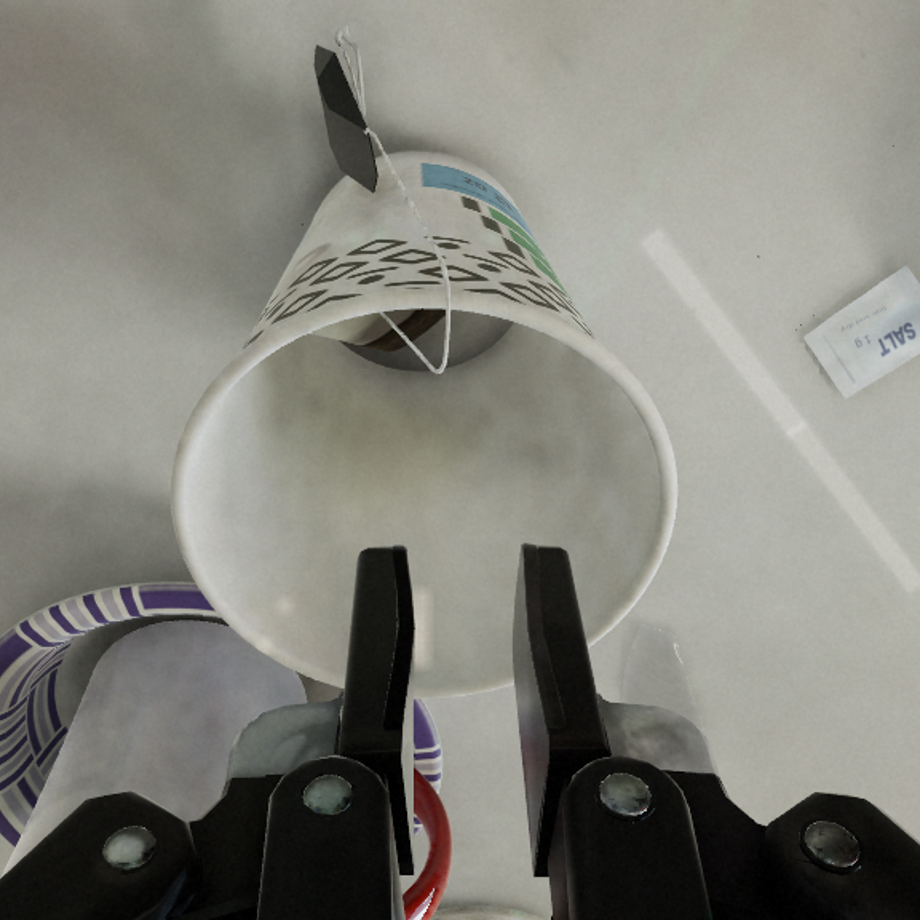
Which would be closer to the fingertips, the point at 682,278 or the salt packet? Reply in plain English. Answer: Out of the point at 682,278 and the salt packet, the TCP is closer to the point at 682,278.
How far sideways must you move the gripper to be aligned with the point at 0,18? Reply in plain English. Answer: With respect to the gripper tips, the lateral displacement of the point at 0,18 is 104 millimeters to the left.
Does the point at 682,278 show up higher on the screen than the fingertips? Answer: Yes.
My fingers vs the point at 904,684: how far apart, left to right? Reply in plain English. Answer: Measured left/right from the fingertips, the point at 904,684 sits 161 millimeters to the right.
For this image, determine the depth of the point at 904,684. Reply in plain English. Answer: Along the camera's viewing axis, the point at 904,684 is 374 millimeters out.
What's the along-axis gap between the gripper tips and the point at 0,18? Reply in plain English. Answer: Counting only the direction the gripper points, the point at 0,18 is ahead of the jaw tips by 155 millimeters.
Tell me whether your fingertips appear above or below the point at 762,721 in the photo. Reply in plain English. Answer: The fingertips appear above the point at 762,721 in the photo.
